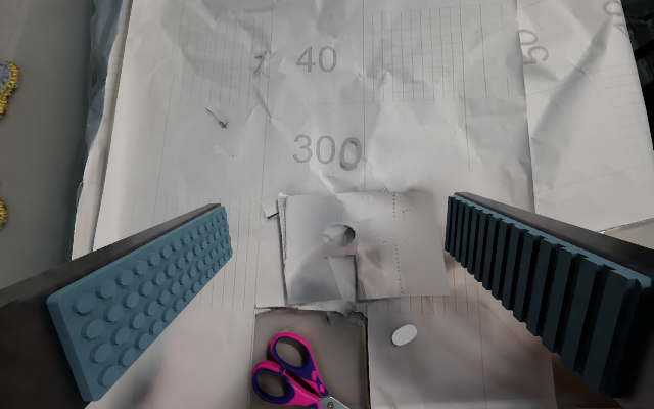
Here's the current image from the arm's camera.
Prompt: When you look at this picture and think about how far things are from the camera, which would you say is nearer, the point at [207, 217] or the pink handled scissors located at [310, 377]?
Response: the point at [207, 217]

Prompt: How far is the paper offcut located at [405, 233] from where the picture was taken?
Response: 0.225 m

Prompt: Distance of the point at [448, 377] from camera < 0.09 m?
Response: no

